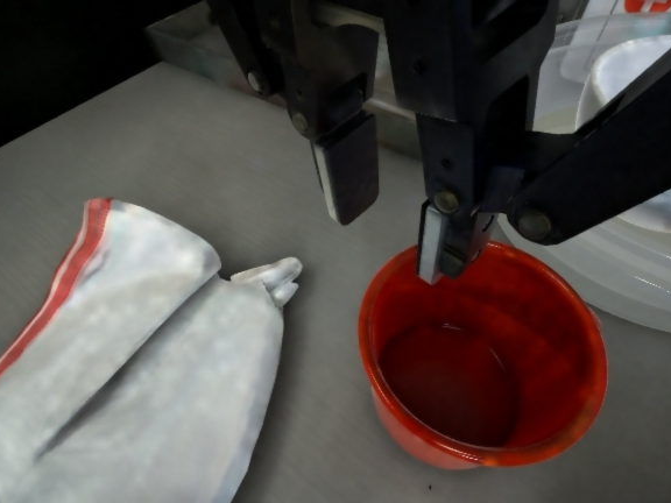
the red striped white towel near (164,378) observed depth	0.195 m
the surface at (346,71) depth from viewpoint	0.091 m
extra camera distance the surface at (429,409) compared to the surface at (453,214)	0.113 m
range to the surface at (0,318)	0.253 m
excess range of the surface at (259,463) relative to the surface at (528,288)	0.029 m
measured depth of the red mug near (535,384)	0.168 m
